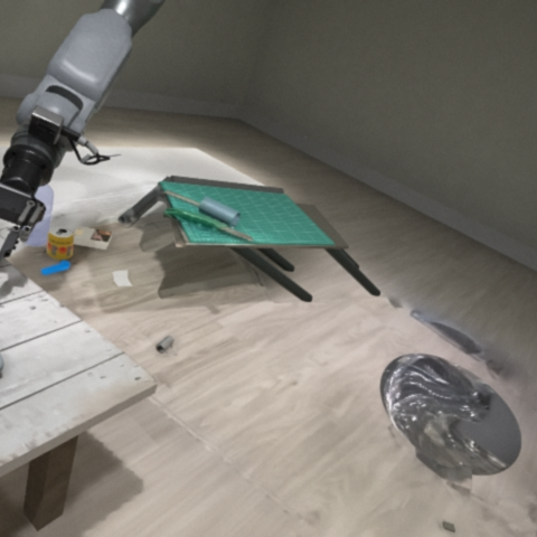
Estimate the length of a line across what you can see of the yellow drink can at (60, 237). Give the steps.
Real size ≈ 8.2 cm
Endpoints: (60, 225), (60, 259)
Size in pixels = 259 − 225 = 34 px
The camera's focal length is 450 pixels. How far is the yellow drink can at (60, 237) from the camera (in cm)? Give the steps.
Depth = focal length × real size / size in pixels = 450 × 8.2 / 34 = 108.5 cm
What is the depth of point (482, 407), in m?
1.03
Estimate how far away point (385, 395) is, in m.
1.00
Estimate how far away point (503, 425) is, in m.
0.96
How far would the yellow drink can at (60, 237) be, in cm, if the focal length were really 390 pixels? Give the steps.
Depth = focal length × real size / size in pixels = 390 × 8.2 / 34 = 94.1 cm
